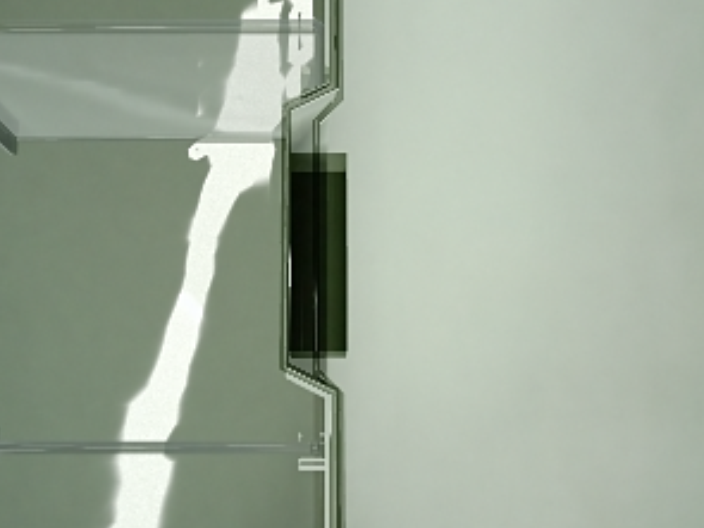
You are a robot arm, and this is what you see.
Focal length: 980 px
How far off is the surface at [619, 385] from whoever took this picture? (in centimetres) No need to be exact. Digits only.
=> 16
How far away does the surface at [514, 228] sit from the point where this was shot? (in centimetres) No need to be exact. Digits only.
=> 17
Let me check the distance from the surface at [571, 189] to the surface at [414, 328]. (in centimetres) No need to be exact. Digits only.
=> 4
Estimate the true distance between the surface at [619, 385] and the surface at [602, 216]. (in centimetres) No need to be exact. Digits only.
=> 3
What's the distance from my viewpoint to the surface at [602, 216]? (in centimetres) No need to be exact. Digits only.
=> 17
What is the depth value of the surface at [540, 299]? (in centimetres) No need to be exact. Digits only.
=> 17
